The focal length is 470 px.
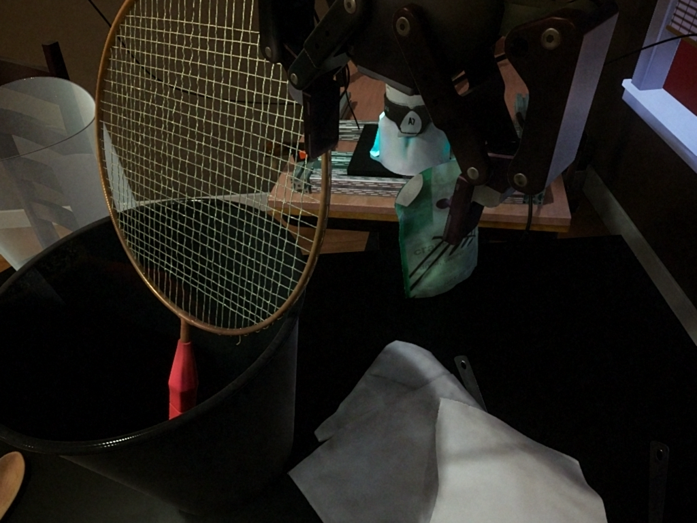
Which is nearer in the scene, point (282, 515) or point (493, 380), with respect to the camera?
point (282, 515)

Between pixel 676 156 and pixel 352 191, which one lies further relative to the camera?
pixel 676 156

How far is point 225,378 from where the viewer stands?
63.5 cm

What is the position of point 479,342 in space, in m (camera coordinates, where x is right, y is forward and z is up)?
(0.186, 0.662, -0.115)

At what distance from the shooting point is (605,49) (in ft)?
0.48

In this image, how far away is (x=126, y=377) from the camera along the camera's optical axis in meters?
0.54

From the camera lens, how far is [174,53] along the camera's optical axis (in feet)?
5.78

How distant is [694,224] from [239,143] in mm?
1685

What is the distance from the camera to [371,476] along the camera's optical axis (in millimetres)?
509

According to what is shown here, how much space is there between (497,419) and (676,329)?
0.32m

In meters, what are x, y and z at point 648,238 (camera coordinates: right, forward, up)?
(1.082, 1.686, 0.085)

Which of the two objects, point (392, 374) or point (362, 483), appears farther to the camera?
point (392, 374)

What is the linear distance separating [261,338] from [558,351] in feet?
1.32

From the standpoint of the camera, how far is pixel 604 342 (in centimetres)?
64.6

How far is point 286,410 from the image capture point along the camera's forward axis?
0.46 m

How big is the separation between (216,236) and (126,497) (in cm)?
32.3

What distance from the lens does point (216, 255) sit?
53.0 centimetres
